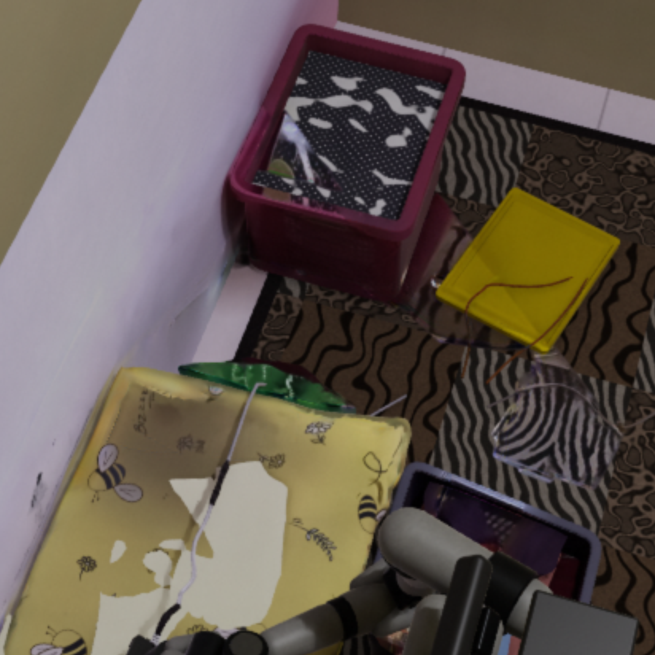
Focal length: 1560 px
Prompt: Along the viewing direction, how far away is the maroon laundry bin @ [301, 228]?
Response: 338 cm.

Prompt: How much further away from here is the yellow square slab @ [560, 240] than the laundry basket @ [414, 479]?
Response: 58 cm.

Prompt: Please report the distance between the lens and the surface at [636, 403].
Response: 341 cm.

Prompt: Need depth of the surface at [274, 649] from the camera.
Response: 222 cm.

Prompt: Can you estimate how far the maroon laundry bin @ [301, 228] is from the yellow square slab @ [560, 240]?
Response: 65 cm.

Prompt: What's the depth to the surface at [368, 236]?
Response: 333 cm.

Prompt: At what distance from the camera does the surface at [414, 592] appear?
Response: 226 cm.

